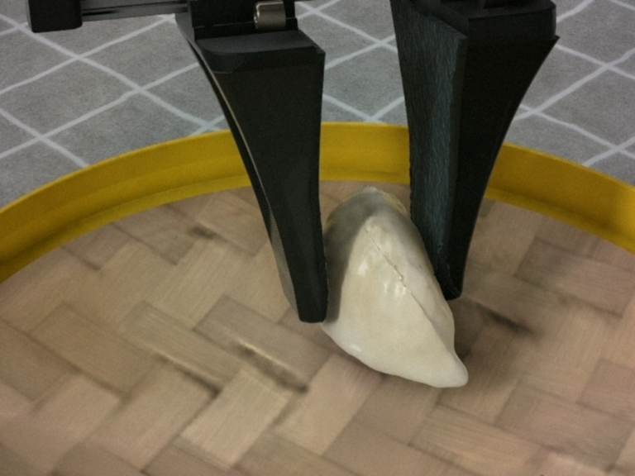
Is the distance from the camera to the spot at column 323, row 98 greater than the distance to the cream white dumpling at column 401, row 315? Answer yes or no.
Yes.

What's the camera's distance to the spot at column 426, row 416? Round it.
37 centimetres.

Which is closer to the camera if you compare the spot at column 404, row 346 and the spot at column 88, row 71?
The spot at column 404, row 346.

From the camera, how far is the spot at column 476, row 36? Round it.
33 centimetres.

